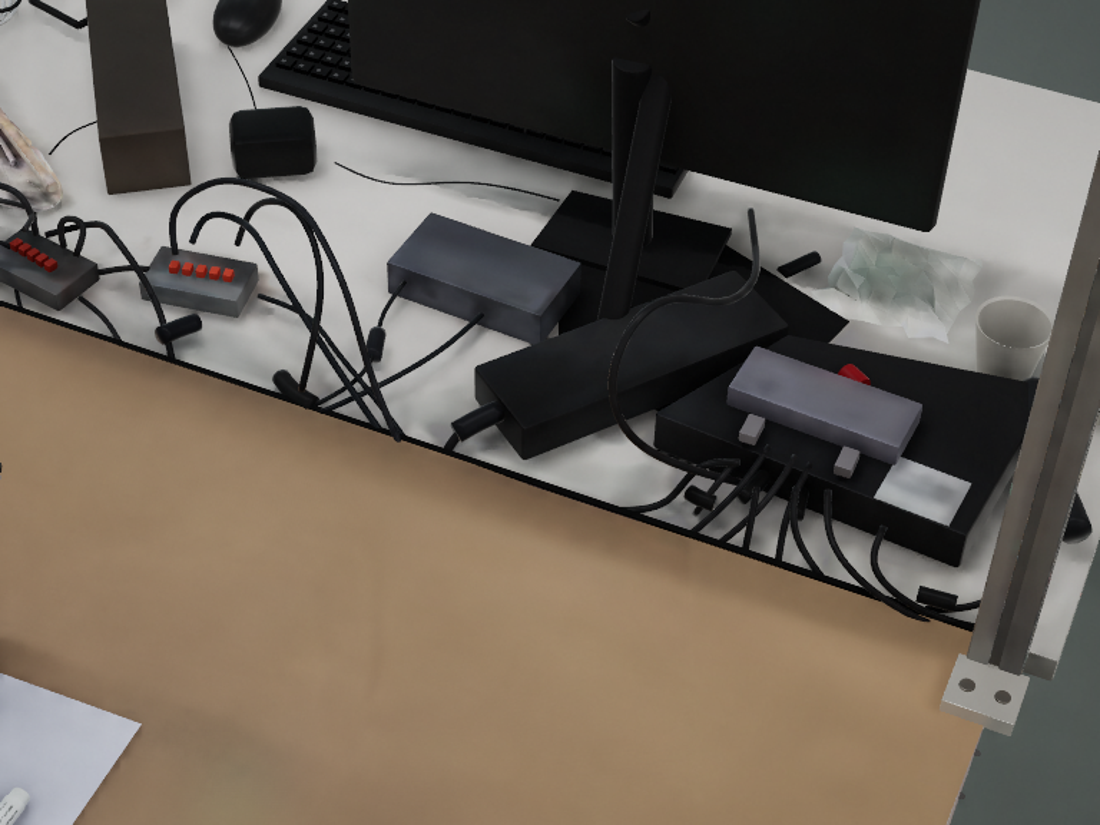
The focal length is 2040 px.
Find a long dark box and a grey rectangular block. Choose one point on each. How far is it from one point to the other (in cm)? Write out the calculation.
Long dark box: pixel (136, 63), depth ≈ 190.2 cm
Grey rectangular block: pixel (781, 377), depth ≈ 162.2 cm
Difference across the image ≈ 64.1 cm
Depth difference = 190.2 - 162.2 = 28.0 cm
Straight-line distance = sqrt(difference across the image^2 + depth difference^2) = sqrt(64.1^2 + 28.0^2) = 69.9 cm
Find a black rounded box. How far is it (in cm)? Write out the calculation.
Position in the image: (272, 146)
Edges: (230, 145), (316, 139)
Apparent span = sqrt((316 - 230)^2 + (145 - 139)^2) = 86 px
True span ≈ 7.7 cm
Depth = focal length * true span / apparent span = 2040 * 7.7 / 86 = 182.7 cm
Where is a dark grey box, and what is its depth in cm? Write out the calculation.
Position in the image: (494, 278)
Edges: (399, 247), (568, 308)
Apparent span = sqrt((568 - 399)^2 + (308 - 247)^2) = 180 px
True span ≈ 15.6 cm
Depth = focal length * true span / apparent span = 2040 * 15.6 / 180 = 176.8 cm
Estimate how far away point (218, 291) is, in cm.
174.2
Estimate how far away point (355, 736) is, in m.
1.426
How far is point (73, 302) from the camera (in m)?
1.759
